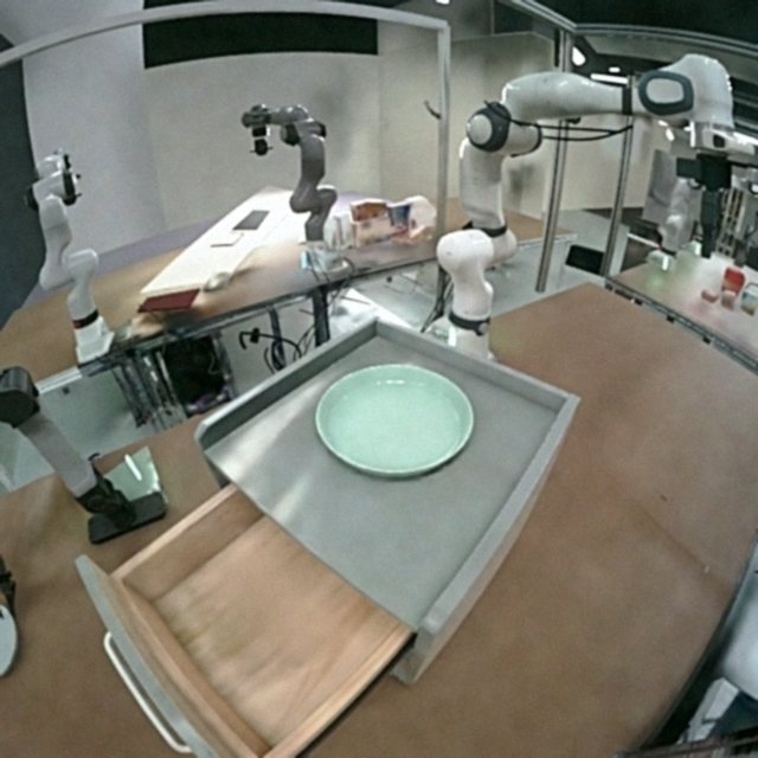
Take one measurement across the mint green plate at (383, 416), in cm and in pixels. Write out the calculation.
Actual size: about 18.5 cm
Opposite edges: (316, 420), (472, 420)
Size in pixels = 472 - 316 = 156 px
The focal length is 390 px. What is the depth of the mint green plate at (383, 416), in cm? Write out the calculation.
Depth = focal length * actual size / size in pixels = 390 * 18.5 / 156 = 46.2 cm
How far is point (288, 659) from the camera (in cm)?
36.3
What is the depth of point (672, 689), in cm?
36.5
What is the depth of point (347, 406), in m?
0.491
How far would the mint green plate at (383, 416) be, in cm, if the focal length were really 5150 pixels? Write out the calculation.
Depth = focal length * actual size / size in pixels = 5150 * 18.5 / 156 = 610.7 cm
